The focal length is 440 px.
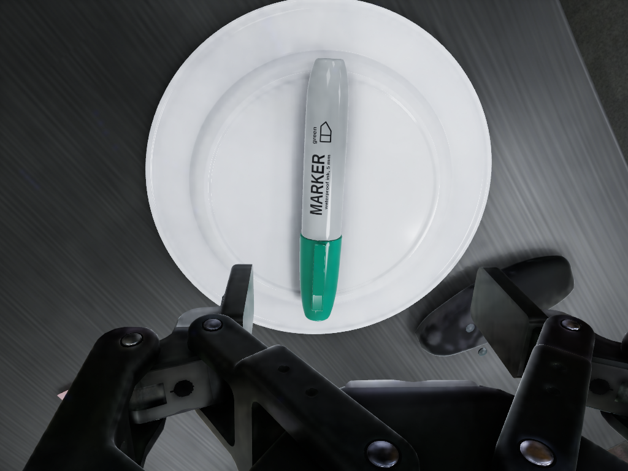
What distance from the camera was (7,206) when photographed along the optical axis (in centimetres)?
23.9

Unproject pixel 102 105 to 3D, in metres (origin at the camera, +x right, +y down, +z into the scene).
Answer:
(-0.106, -0.065, 0.222)

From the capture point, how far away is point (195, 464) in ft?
1.045

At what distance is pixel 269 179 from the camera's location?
22.9 cm

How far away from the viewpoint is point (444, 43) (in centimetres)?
22.1

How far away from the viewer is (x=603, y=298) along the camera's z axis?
0.286 meters

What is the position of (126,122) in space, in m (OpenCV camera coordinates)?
(-0.096, -0.058, 0.226)

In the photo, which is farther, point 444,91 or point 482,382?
point 482,382

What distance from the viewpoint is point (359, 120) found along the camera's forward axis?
0.723 ft

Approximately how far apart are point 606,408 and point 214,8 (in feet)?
0.713

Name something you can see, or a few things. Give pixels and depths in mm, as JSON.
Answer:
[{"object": "green marker", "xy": [321, 91], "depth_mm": 198}]

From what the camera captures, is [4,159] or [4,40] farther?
[4,159]

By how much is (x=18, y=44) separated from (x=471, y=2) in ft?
0.714

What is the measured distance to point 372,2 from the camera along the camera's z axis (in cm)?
21.2

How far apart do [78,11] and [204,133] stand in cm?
7.8

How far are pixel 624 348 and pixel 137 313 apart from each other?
243mm

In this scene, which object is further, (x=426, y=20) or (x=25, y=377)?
(x=25, y=377)

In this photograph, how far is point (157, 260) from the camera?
256 mm
